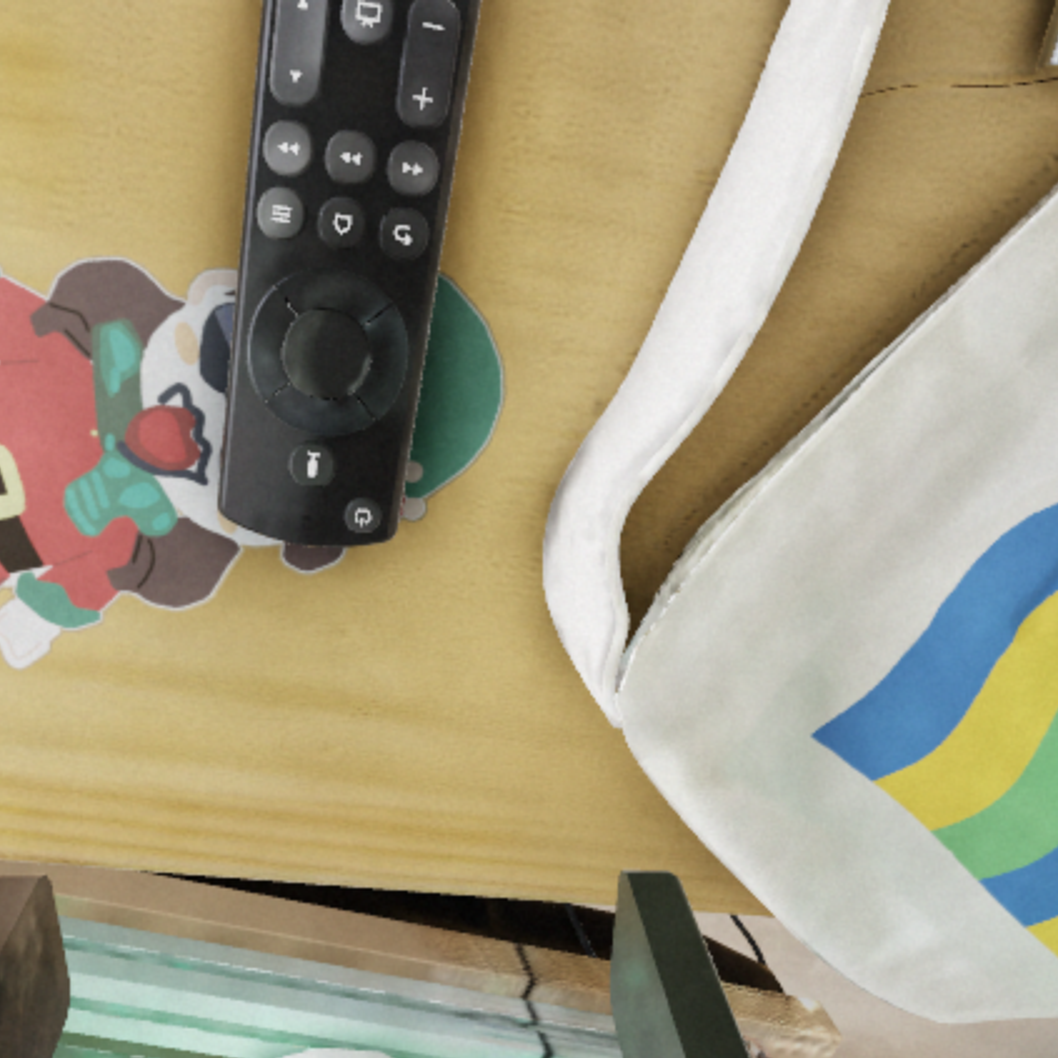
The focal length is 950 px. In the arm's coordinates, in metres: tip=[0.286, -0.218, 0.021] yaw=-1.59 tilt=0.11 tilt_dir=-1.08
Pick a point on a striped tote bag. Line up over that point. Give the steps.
Striped tote bag: at (991, 754)
Spot straight below the gripper: (322, 596)
Offset right in the picture ≈ 0.166 m
Offset up in the picture ≈ -0.046 m
Picture right, in the arm's axes = (cos(yaw), sin(yaw)) = (cos(-1.59), sin(-1.59)) = (-0.019, -1.000)
Picture up, in the arm's axes = (-sin(yaw), cos(yaw)) = (1.000, -0.019)
Move = offset right × picture right + offset up × picture up = 0.166 × (-0.019, -1.000) + (-0.046) × (1.000, -0.019) = (-0.049, -0.165) m
Goal = tip + move = (0.286, -0.218) + (-0.049, -0.165) = (0.237, -0.383) m
Length of the move = √((-0.049)² + (-0.165)²) = 0.172 m
Lined up before the move (within 0.02 m)? 0.172 ≥ 0.02, so no
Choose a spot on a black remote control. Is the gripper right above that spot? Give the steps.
Black remote control: at (331, 178)
Spot straight below the gripper: (322, 596)
Offset right in the picture ≈ 0.004 m
Offset up in the picture ≈ 0.085 m
Picture right, in the arm's axes = (cos(yaw), sin(yaw)) = (cos(-1.59), sin(-1.59)) = (-0.019, -1.000)
Picture up, in the arm's axes = (-sin(yaw), cos(yaw)) = (1.000, -0.019)
Move = offset right × picture right + offset up × picture up = 0.004 × (-0.019, -1.000) + 0.085 × (1.000, -0.019) = (0.085, -0.006) m
Goal = tip + move = (0.286, -0.218) + (0.085, -0.006) = (0.371, -0.224) m
Length of the move = √(0.085² + (-0.006)²) = 0.085 m
Lined up (within 0.02 m)? 0.085 ≥ 0.02, so no
